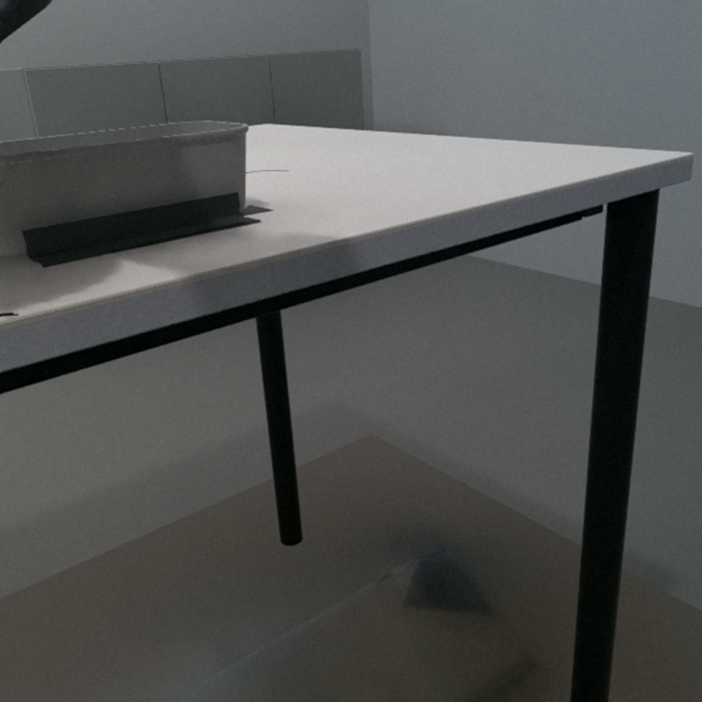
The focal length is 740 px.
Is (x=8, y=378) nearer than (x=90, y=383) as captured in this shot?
Yes

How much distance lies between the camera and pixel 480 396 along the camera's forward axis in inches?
75.16

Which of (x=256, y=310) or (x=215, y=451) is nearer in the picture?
(x=256, y=310)

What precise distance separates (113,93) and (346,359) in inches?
41.36

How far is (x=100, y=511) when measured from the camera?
1.52 m

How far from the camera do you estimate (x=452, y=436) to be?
1.73m

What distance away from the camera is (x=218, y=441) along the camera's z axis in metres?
1.76

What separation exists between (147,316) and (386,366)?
1.77 metres

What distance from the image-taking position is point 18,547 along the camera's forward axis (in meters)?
1.42

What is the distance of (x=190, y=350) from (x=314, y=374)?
0.47 m

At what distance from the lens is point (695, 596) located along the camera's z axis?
1.19 m

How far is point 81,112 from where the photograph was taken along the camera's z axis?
7.091 ft

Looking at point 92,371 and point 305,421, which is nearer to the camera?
point 305,421

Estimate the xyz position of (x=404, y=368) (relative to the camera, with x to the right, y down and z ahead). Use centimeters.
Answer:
(15.1, 4.8, 210.6)

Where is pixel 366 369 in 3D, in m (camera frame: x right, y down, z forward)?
(0.045, 0.052, 2.114)

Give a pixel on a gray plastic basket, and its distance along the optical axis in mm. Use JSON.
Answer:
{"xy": [91, 208], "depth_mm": 444}

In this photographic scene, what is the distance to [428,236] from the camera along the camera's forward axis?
1.555 ft

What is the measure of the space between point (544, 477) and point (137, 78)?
5.451 feet
